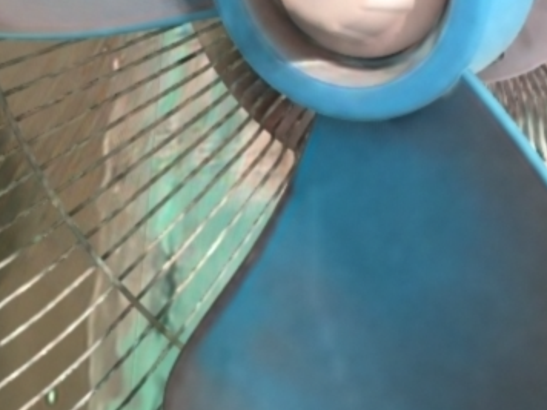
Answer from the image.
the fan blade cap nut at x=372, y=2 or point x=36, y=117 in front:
The fan blade cap nut at x=372, y=2.
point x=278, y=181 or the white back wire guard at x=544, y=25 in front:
The white back wire guard at x=544, y=25.
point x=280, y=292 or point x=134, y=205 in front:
Point x=280, y=292.
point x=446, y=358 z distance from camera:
46.1 cm.
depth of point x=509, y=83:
47.5 cm.
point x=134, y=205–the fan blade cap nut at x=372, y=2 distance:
62.2 cm.
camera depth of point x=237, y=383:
51.0 cm.
